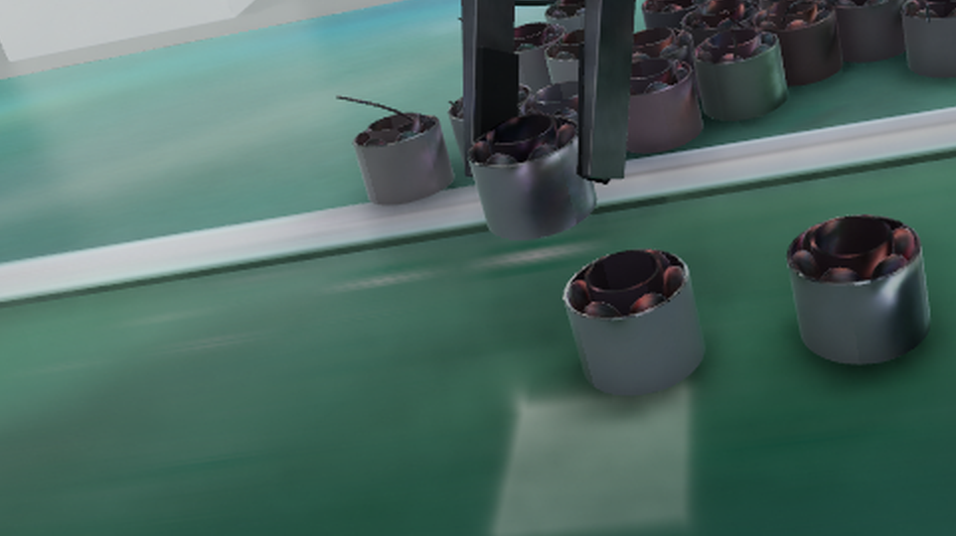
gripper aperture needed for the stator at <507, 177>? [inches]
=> About 1.6 in.
